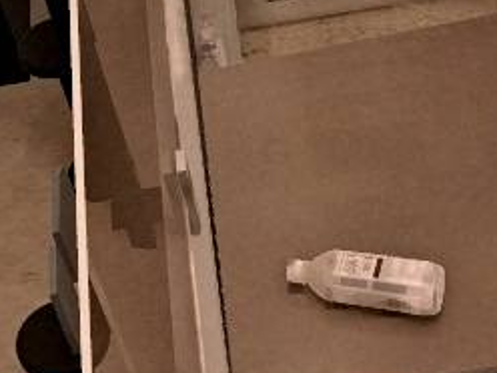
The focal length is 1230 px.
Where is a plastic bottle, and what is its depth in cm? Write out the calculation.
Position in the image: (405, 289)
Edges: (286, 268), (442, 291)
Apparent size = sqrt((442 - 286)^2 + (291 - 268)^2) = 158 px
True size: about 20.5 cm
Distance = focal length * true size / apparent size = 1230 * 20.5 / 158 = 159.6 cm
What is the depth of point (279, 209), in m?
1.74
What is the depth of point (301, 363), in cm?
158.0
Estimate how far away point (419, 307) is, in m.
1.56
